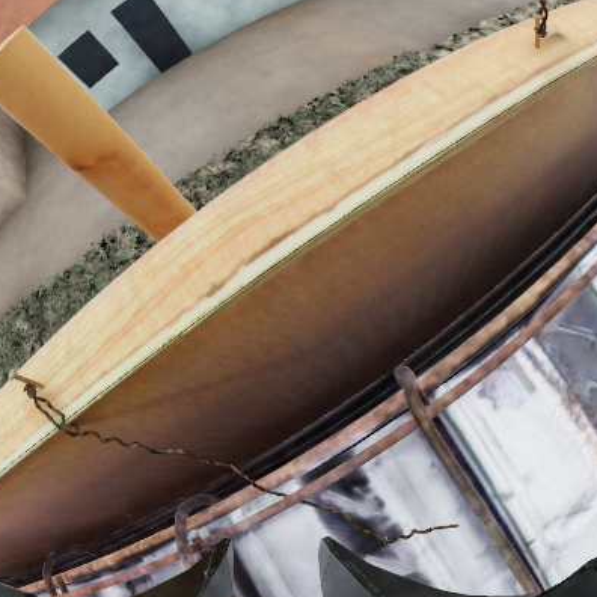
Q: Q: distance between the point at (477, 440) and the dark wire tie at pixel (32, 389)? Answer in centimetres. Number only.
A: 24.5
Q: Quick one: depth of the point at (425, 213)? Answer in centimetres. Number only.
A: 15.9
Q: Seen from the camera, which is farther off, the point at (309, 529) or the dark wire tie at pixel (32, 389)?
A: point at (309, 529)
